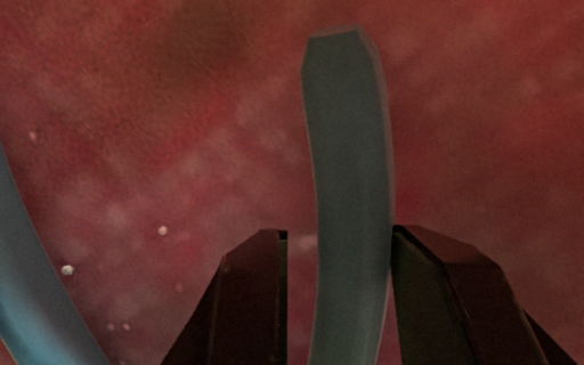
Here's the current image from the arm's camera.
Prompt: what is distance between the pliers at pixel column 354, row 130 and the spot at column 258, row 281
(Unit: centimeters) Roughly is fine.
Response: approx. 3 cm

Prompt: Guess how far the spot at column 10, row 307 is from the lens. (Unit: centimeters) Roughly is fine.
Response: approx. 13 cm

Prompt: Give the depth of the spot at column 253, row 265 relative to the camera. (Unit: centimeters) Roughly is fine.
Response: approx. 8 cm

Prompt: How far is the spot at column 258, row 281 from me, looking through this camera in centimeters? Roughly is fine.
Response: approx. 8 cm

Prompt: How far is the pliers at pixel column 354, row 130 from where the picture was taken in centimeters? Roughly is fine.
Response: approx. 10 cm

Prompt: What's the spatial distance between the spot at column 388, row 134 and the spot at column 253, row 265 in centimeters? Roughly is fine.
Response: approx. 3 cm

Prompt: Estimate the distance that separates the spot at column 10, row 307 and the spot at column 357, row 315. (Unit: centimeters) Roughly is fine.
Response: approx. 7 cm

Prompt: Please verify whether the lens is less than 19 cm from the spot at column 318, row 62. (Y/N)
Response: Y

